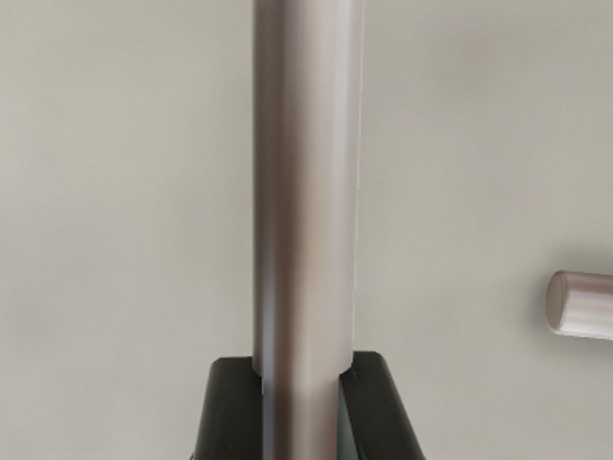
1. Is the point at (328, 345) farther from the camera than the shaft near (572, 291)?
no
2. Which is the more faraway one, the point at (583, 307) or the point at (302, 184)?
the point at (583, 307)
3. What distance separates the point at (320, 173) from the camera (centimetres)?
about 7.1 centimeters
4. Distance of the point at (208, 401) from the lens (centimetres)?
about 7.4 centimeters
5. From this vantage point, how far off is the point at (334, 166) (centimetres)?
about 7.2 centimeters
